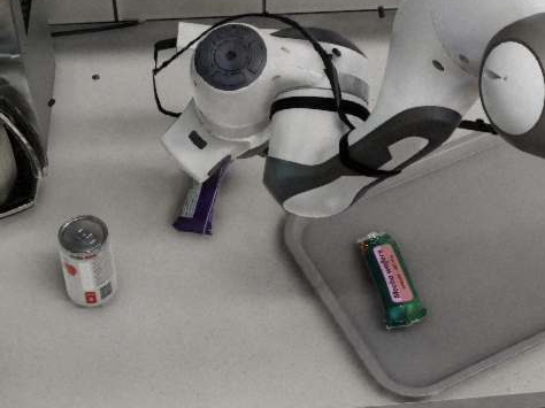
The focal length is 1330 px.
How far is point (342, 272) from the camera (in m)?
1.57
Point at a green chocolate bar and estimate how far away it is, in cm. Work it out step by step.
Location: (373, 244)
Opposite edges: (375, 286), (408, 271)
Apparent size = √((408 − 375)² + (286 − 271)²) = 36 px
Real size ≈ 4.3 cm
Distance from the camera = focal length × real size ÷ apparent size = 1330 × 4.3 ÷ 36 = 158.9 cm
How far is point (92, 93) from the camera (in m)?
1.73
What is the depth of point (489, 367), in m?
1.48
